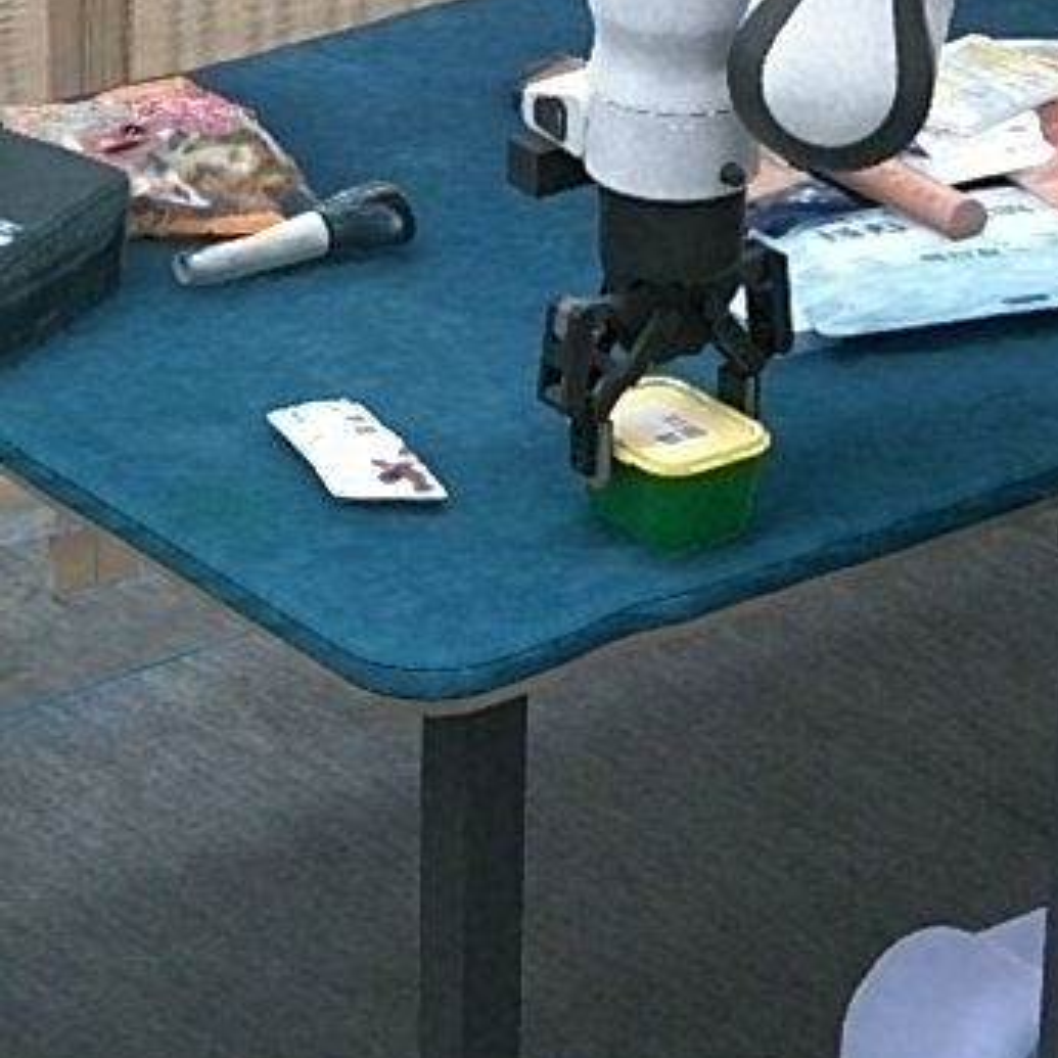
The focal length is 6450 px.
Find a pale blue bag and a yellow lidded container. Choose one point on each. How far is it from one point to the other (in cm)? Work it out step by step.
Pale blue bag: at (976, 274), depth ≈ 357.3 cm
Yellow lidded container: at (633, 495), depth ≈ 328.5 cm
Difference in the image plane ≈ 21.4 cm
Depth difference = 357.3 - 328.5 = 28.8 cm
Distance = √(difference in the image plane² + depth difference²) = √(21.4² + 28.8²) = 35.9 cm
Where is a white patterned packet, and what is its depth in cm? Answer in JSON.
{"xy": [375, 473], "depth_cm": 331.9}
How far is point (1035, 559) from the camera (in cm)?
499.2
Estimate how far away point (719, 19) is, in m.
3.160
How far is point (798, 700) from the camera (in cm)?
476.4
